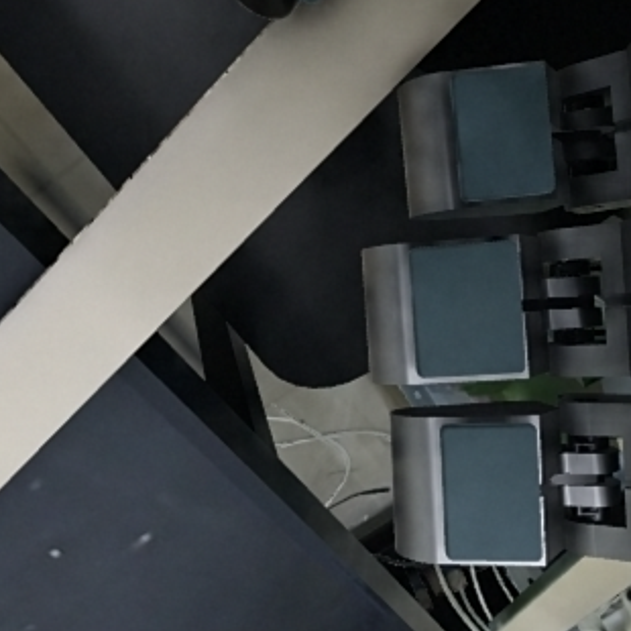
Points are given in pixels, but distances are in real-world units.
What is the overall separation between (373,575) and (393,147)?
438mm

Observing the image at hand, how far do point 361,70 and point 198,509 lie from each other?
112 millimetres

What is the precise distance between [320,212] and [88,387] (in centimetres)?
47.1

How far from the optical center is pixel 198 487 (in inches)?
6.40

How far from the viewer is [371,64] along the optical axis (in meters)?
0.119

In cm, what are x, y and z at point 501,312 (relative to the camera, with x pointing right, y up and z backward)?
(3.0, 0.0, -10.9)

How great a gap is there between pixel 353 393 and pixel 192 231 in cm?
112.5

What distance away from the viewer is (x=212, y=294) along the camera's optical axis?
605mm

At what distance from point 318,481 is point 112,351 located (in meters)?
1.236

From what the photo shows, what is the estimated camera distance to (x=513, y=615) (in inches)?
24.73

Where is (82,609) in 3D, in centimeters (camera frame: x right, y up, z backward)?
(-6.3, -7.9, -17.4)

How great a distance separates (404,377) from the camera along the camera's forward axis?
113 mm

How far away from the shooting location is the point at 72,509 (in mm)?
156

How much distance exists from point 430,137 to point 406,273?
2.5cm

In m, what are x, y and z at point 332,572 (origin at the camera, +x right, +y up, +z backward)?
(0.004, -0.075, -0.191)

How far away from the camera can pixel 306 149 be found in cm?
12.3

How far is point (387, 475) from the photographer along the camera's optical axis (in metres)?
1.365

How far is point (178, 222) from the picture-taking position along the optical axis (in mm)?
124
